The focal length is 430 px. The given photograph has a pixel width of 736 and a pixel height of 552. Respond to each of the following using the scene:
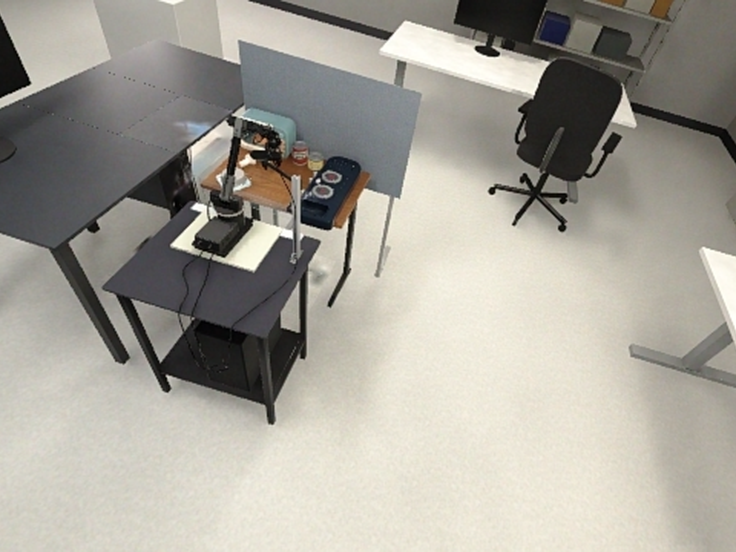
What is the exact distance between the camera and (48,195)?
156.7cm

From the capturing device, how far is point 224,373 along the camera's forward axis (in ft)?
5.51

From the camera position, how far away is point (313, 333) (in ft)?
7.12

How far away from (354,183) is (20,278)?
167.7 cm

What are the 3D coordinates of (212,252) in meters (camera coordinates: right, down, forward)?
(-0.515, -0.080, 1.500)

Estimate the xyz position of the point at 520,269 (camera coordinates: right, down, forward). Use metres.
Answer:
(0.992, -0.044, 2.661)

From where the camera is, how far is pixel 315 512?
1.63 metres

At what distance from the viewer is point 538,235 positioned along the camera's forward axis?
114.93 inches

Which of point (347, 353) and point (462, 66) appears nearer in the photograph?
point (347, 353)

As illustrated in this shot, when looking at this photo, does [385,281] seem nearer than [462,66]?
Yes

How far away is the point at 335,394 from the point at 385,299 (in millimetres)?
628

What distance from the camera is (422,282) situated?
2484 millimetres

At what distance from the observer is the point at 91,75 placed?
84.34 inches

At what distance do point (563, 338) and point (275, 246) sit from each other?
1677 mm

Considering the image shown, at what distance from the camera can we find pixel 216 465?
1718 millimetres

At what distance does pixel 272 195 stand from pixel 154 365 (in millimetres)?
800

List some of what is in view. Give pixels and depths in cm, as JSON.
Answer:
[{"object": "dark blue toy stove", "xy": [327, 189], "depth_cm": 178.7}]

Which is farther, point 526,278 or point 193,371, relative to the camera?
point 526,278
